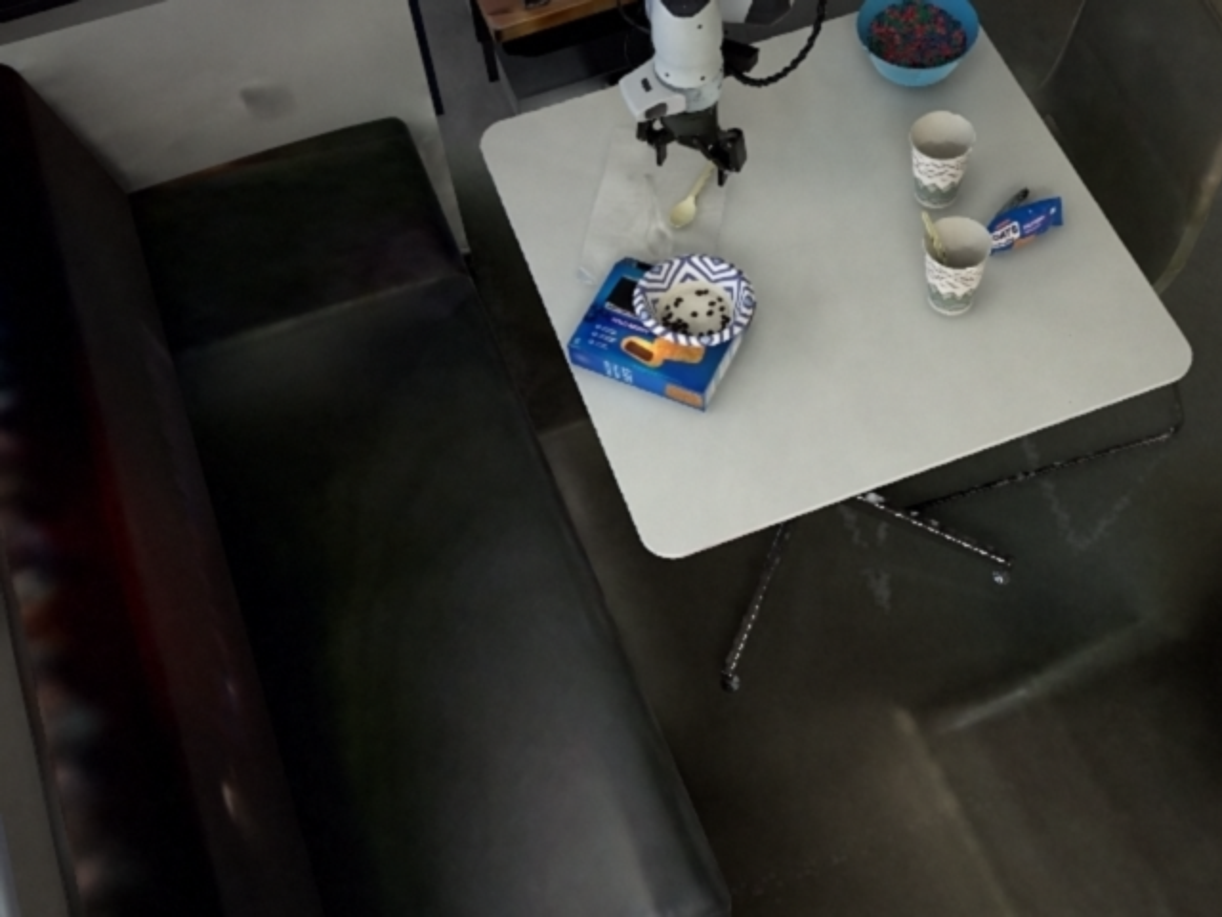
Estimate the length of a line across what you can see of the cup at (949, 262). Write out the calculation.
Actual size ≈ 12.9 cm
Opposite edges: (933, 307), (966, 218)
Size in pixels = √((966 − 933)² + (307 − 218)²) = 95 px
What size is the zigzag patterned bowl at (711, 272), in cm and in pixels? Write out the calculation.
Actual size ≈ 15.4 cm
Opposite edges: (633, 299), (754, 299)
Size in pixels = 754 − 633 = 121 px
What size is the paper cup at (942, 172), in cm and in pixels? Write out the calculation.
Actual size ≈ 13.3 cm
Opposite edges: (942, 110), (942, 208)
Size in pixels = 208 − 110 = 98 px
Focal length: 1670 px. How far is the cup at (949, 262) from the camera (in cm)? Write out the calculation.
Depth = focal length × actual size / size in pixels = 1670 × 12.9 / 95 = 226.8 cm
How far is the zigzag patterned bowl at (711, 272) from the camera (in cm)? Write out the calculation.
Depth = focal length × actual size / size in pixels = 1670 × 15.4 / 121 = 212.5 cm
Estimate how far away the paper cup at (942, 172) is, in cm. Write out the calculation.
Depth = focal length × actual size / size in pixels = 1670 × 13.3 / 98 = 226.6 cm
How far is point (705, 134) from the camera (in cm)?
220.4
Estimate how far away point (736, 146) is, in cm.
219.7
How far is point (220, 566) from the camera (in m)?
2.297
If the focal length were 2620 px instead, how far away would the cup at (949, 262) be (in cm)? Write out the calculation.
Depth = focal length × actual size / size in pixels = 2620 × 12.9 / 95 = 355.8 cm
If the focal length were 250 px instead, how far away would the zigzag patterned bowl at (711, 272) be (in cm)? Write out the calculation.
Depth = focal length × actual size / size in pixels = 250 × 15.4 / 121 = 31.8 cm
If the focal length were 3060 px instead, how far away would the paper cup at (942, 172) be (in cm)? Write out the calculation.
Depth = focal length × actual size / size in pixels = 3060 × 13.3 / 98 = 415.3 cm
